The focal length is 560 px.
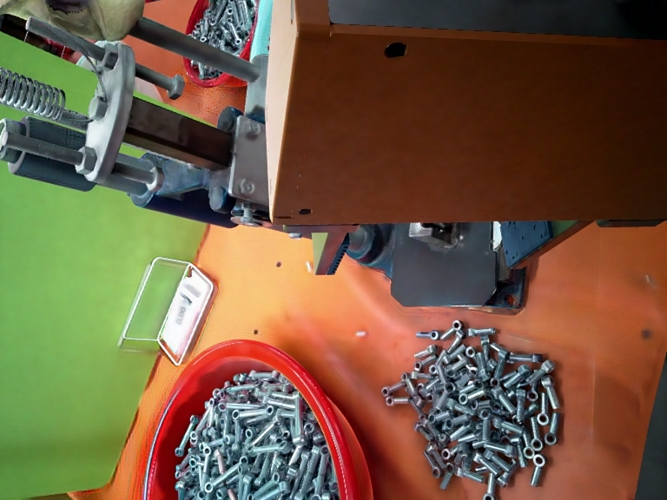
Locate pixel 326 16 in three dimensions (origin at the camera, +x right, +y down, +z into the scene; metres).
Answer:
(-0.001, -0.042, 0.100)

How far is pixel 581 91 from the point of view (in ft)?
0.40

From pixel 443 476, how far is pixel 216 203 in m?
0.35

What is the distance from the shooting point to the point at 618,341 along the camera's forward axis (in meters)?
0.45

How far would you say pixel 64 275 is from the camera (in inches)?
29.76

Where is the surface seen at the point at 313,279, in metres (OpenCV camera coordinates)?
(-0.024, 0.036, 0.697)

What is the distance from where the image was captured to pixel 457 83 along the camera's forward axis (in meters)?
0.12

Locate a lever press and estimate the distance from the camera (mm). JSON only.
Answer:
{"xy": [232, 192], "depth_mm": 346}

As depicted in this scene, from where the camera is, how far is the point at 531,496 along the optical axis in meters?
0.47

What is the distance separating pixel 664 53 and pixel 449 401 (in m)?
0.45

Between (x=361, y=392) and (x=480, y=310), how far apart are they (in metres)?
0.17

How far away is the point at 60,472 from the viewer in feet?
2.83

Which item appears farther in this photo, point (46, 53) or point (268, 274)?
point (268, 274)

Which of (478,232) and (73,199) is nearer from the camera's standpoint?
(478,232)

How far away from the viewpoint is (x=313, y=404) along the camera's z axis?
52.4cm

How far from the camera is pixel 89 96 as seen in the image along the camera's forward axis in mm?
694

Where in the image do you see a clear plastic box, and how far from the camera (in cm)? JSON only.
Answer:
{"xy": [158, 283], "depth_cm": 84.5}

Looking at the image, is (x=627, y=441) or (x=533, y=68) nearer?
(x=533, y=68)

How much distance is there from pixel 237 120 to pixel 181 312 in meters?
0.55
